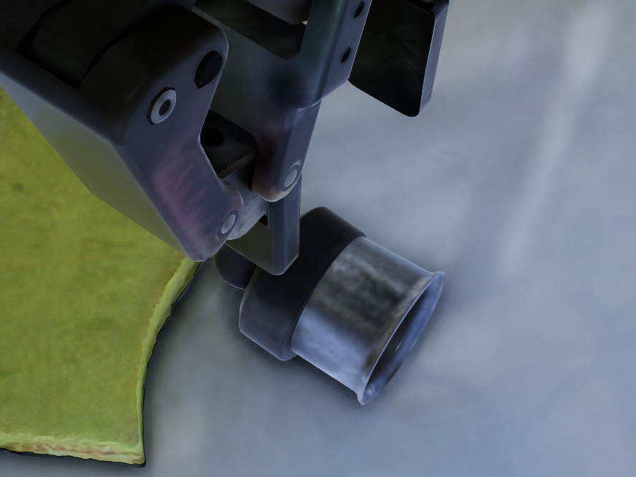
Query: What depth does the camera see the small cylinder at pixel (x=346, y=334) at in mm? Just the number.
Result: 287
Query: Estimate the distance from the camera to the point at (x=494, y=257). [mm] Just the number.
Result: 337
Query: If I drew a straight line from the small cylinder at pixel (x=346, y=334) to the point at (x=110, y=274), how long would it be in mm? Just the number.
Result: 68
